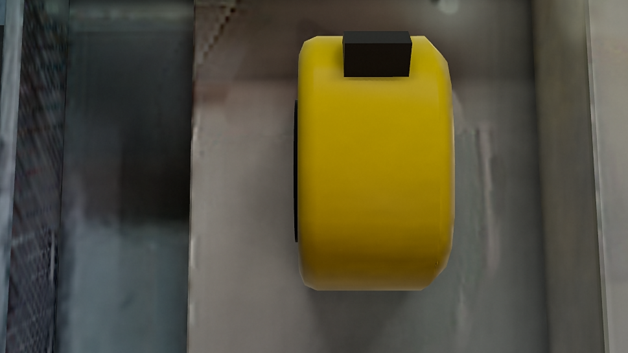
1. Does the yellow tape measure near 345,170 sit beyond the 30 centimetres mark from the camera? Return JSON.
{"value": false}
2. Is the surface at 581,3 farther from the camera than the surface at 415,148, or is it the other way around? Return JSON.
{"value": "surface at 581,3"}
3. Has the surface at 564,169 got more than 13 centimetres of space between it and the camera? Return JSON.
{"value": true}
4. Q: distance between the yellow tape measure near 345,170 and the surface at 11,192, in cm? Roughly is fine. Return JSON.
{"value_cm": 9}
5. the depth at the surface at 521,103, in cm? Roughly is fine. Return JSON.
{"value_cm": 19}
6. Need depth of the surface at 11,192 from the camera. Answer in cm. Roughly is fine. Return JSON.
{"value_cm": 18}
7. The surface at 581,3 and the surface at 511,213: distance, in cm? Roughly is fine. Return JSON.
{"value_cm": 6}
